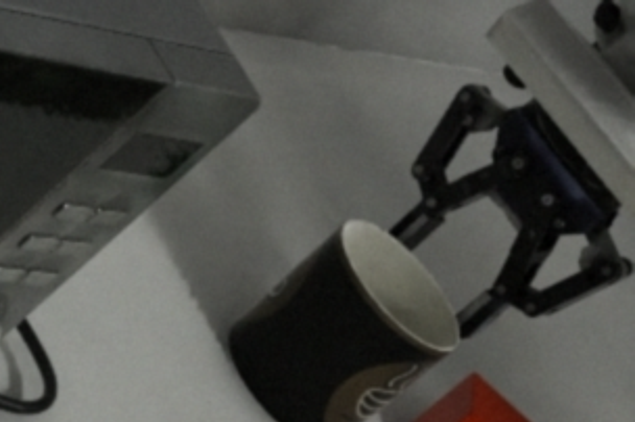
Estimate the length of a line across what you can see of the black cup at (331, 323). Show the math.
Physical size ≈ 8.8 cm
Edges: (286, 274), (397, 396)
Size in the image = √((397 - 286)² + (396 - 274)²) = 165 px
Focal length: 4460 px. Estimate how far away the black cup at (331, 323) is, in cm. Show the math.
Distance from the camera = focal length × physical size / size in the image = 4460 × 8.8 / 165 = 237.9 cm
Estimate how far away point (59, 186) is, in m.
1.907
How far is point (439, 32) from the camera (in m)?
2.881
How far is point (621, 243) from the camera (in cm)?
296.1
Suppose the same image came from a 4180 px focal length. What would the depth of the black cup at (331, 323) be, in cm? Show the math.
Distance from the camera = focal length × physical size / size in the image = 4180 × 8.8 / 165 = 222.9 cm
